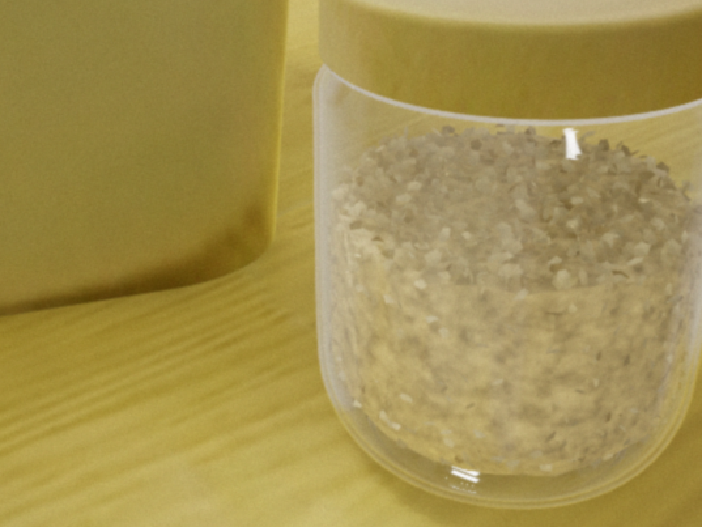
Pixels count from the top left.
Query: The spot at pixel <32, 200> is how far from the camera? (Unit: mm)
Result: 291 millimeters
Query: Depth to the spot at pixel <194, 96>, please. (Unit: mm)
Result: 291 millimeters
Query: What depth would a depth sensor at the camera report for the spot at pixel <422, 5>? (Unit: mm)
Result: 191 millimeters
Query: The spot at pixel <409, 20> vs the spot at pixel <63, 222>: is the first one nearer the camera? (yes/no)
Result: yes
Query: How far does the spot at pixel <409, 20> sit from the spot at pixel <194, 96>? (Unit: mm)
Result: 117 millimeters
Query: How far into the scene is the spot at pixel <33, 259>, counting from the camera? (Unit: mm)
Result: 301 millimeters
Query: I'd like the distance from the camera to the spot at pixel <1, 232>. (Unit: mm)
Result: 293 millimeters
Query: What is the Euclidean distance between the spot at pixel <33, 259> and the spot at pixel <63, 222>? (Unit: mm)
Result: 14 millimeters
